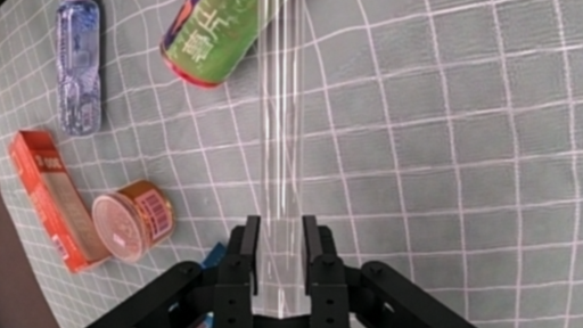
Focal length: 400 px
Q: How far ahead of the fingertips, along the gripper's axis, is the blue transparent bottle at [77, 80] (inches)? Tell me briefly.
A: Something like 9.5in.
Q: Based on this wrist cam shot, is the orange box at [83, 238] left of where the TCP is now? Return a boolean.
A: true
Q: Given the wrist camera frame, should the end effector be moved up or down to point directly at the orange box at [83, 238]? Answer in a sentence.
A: That's a move down.
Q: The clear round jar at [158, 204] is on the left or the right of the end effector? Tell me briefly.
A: Left, that's it.
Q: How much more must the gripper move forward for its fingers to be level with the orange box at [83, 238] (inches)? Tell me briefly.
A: 11.2in.
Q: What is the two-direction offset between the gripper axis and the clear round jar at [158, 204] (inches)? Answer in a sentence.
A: To line the gripper up with the clear round jar at [158, 204] in its own frame, it should move 5.3in to the left and 3.7in down.
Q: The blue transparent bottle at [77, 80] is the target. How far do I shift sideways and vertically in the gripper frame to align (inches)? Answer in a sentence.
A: It's 8.9in to the left and 1.7in up in the gripper's frame.
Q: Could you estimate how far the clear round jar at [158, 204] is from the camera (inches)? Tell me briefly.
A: 16.8in or so.
